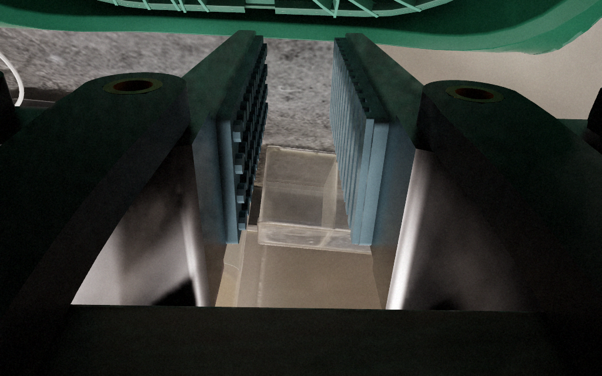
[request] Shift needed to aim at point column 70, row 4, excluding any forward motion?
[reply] Translate 7.6 centimeters left and 1.4 centimeters up.
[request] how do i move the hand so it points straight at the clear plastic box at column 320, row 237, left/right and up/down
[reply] Translate 2.2 centimeters right and 22.4 centimeters down.
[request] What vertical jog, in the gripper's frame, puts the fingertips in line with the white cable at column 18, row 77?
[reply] The gripper should go 4.5 centimeters down.
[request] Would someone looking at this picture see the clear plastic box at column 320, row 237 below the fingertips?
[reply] Yes.
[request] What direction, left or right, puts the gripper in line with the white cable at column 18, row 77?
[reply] Hmm, left.
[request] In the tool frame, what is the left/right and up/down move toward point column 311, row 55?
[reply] It's 0.8 centimeters right and 3.1 centimeters down in the gripper's frame.
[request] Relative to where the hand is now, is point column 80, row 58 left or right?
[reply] Confirmed: left.
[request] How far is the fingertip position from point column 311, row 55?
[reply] Around 17.1 centimeters to point column 311, row 55.
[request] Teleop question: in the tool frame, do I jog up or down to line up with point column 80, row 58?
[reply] In the gripper's own frame, pointing straight at point column 80, row 58 requires the gripper to move down.
